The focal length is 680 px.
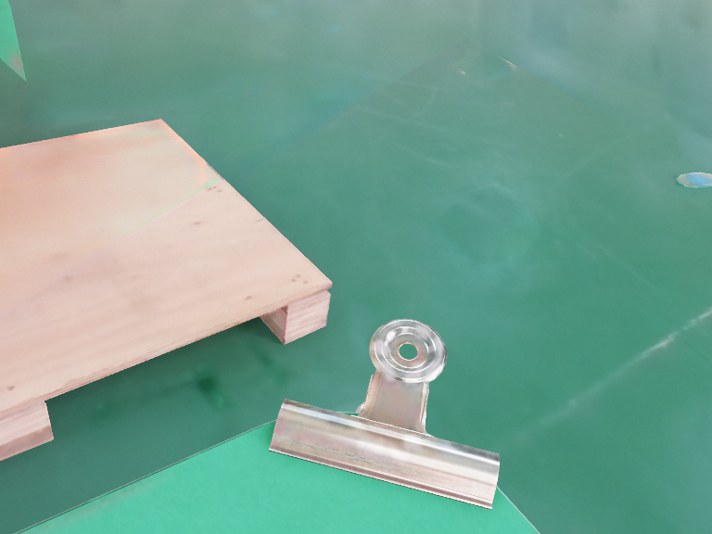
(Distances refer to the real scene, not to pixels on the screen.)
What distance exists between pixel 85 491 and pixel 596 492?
0.74 metres

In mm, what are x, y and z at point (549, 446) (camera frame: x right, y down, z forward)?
(312, 289, 1095)

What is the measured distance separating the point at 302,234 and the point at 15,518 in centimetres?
77.2

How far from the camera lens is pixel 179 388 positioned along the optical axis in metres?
1.08

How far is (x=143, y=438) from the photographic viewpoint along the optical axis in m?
1.00

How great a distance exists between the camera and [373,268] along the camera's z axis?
1.40 m

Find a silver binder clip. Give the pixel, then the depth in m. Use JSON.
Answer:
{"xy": [392, 425], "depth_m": 0.229}

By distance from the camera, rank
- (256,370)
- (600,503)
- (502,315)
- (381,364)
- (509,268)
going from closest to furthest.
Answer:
(381,364), (600,503), (256,370), (502,315), (509,268)

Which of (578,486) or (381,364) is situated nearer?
(381,364)

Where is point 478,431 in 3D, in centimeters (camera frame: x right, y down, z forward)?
(19.9, 26.6, 109.9)

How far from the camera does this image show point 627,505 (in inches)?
40.39

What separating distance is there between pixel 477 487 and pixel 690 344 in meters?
1.29

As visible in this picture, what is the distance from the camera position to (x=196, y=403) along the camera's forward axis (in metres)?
1.06

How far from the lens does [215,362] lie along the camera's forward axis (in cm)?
113.8

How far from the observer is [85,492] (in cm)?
92.2

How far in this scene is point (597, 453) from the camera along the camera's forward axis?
109.6cm

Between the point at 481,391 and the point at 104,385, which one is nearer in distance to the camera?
the point at 104,385

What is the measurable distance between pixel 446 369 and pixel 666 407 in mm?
394
